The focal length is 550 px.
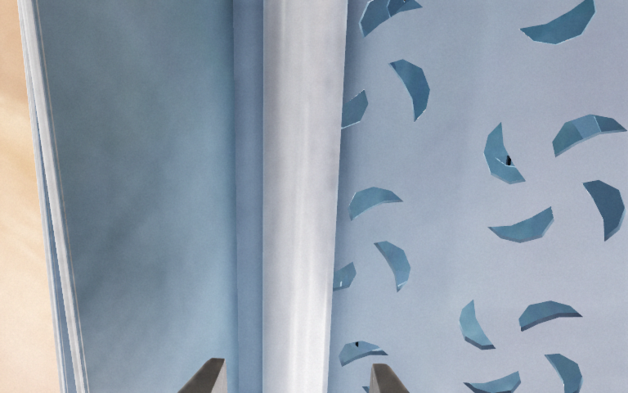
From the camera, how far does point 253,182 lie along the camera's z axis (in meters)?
0.130

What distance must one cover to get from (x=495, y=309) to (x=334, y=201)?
0.043 metres

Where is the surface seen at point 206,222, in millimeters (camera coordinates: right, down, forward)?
(-24, 6, 120)

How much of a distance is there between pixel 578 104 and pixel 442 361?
0.065 meters

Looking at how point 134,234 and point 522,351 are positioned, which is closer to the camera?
point 134,234

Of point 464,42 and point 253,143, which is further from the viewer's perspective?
point 253,143

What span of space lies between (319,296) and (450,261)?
0.098 ft

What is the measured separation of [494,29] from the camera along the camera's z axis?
0.339 ft

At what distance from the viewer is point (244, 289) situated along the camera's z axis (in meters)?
0.141

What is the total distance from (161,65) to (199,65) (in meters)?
0.013

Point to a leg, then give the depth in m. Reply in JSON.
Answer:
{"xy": [292, 361], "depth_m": 0.124}

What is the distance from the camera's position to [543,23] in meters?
0.100

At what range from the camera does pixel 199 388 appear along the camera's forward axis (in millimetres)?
90

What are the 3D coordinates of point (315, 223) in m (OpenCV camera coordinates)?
(0.000, 0.006, 0.113)

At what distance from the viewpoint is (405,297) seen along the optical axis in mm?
127

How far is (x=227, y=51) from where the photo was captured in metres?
0.118

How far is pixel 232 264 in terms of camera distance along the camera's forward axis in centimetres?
13.6

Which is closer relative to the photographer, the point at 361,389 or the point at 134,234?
the point at 134,234
